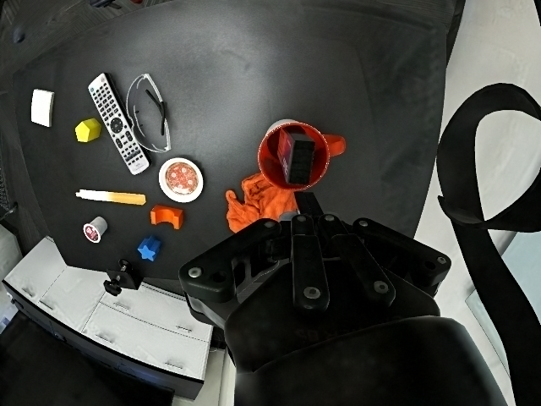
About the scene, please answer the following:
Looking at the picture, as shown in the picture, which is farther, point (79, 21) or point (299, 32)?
point (79, 21)

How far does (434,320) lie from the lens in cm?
3.7

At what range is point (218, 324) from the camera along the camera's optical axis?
0.081m

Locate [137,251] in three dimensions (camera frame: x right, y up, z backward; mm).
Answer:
(-322, -118, -492)

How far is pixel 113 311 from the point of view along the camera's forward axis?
52.83 inches

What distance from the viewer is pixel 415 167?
407mm

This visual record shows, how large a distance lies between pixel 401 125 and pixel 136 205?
552 mm

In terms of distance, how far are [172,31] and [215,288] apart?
0.405m

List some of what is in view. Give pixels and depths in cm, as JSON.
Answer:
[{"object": "white coffee pod", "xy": [99, 227], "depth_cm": 42.4}, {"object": "clear safety glasses", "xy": [132, 112], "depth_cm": 34.1}, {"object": "black clamp", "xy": [125, 278], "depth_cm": 47.6}, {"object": "black eraser", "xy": [297, 145], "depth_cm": 25.1}]

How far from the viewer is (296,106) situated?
358 millimetres

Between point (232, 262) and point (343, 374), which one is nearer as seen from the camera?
point (343, 374)

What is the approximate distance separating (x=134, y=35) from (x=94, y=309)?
1.825m

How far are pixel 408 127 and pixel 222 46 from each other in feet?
1.177

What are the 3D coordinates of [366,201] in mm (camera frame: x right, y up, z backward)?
(193, 3, -440)

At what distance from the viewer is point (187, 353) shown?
1.335 metres

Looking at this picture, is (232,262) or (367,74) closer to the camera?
(232,262)

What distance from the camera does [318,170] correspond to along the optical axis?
0.307 meters

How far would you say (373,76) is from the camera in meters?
0.331
